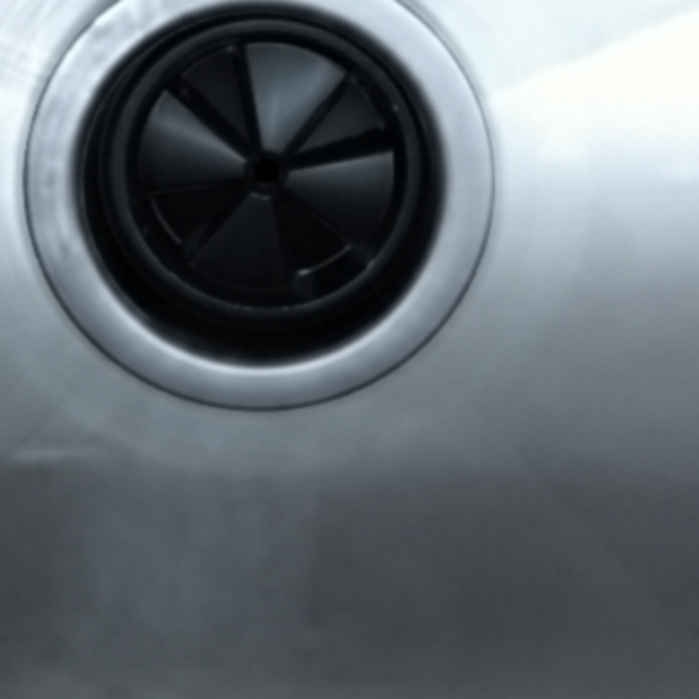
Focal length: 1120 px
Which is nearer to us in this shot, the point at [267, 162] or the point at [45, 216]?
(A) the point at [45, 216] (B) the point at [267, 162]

A

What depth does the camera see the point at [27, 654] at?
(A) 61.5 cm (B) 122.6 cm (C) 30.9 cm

C

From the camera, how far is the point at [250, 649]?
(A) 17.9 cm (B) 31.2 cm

B

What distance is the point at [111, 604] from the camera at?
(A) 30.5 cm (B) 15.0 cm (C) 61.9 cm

A

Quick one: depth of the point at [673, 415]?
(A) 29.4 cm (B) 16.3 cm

A

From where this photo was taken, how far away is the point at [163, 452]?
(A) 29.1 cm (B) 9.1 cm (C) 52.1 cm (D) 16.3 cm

A

